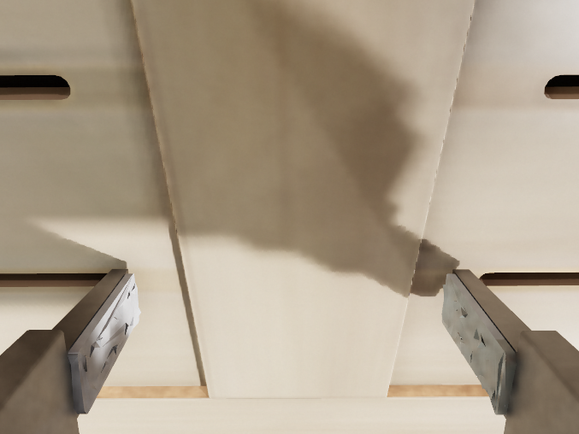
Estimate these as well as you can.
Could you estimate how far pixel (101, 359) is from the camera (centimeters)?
The depth is 11.0 cm.
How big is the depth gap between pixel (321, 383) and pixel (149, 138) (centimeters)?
About 5.4 cm further away.
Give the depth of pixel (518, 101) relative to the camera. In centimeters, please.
10.7 cm or so.
